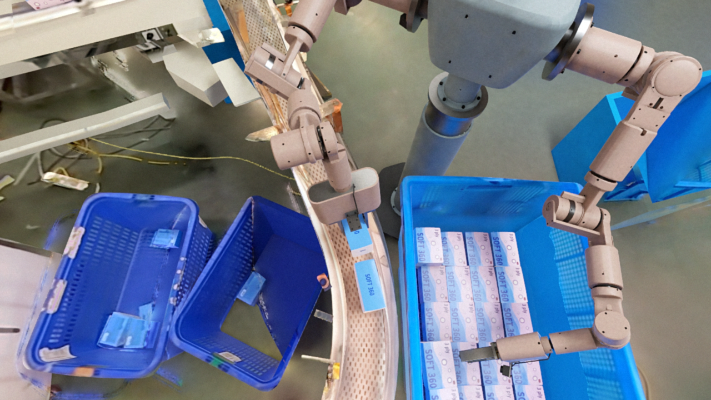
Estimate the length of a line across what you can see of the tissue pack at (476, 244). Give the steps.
Physical size: about 12.2 cm
Edges: (475, 232), (480, 266)
Size in pixels = sqrt((480 - 475)^2 + (266 - 232)^2) = 34 px
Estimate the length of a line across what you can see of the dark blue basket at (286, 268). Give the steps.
Physical size: about 48.2 cm
Edges: (207, 263), (309, 317)
Size in pixels = sqrt((309 - 207)^2 + (317 - 263)^2) = 115 px
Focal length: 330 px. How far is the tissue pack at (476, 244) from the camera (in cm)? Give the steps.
Distance from the camera = focal length * physical size / size in pixels = 330 * 12.2 / 34 = 118.4 cm
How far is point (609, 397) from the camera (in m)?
0.87
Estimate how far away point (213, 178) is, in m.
1.92
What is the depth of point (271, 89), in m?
0.75
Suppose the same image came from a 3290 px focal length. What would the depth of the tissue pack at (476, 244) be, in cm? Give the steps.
Distance from the camera = focal length * physical size / size in pixels = 3290 * 12.2 / 34 = 1180.5 cm
